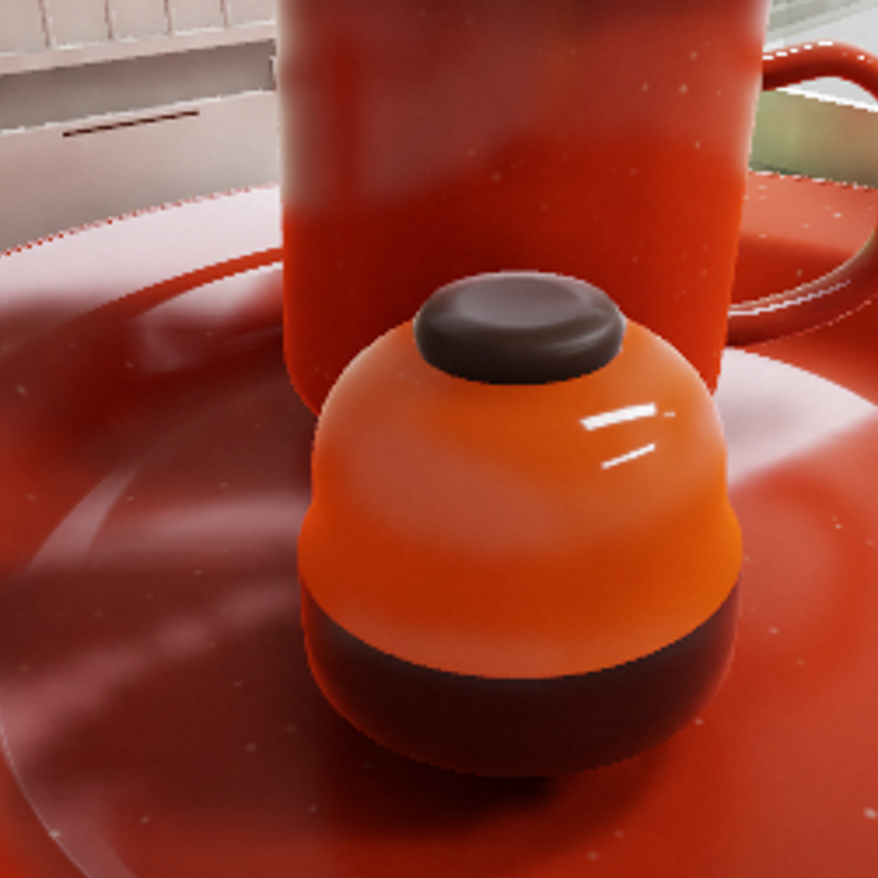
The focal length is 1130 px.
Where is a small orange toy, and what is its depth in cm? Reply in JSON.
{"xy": [603, 547], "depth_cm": 11.2}
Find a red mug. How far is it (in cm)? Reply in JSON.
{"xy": [470, 166], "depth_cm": 15.7}
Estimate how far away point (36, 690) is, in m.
0.143
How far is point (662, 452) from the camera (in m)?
0.117
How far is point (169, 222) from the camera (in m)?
0.246
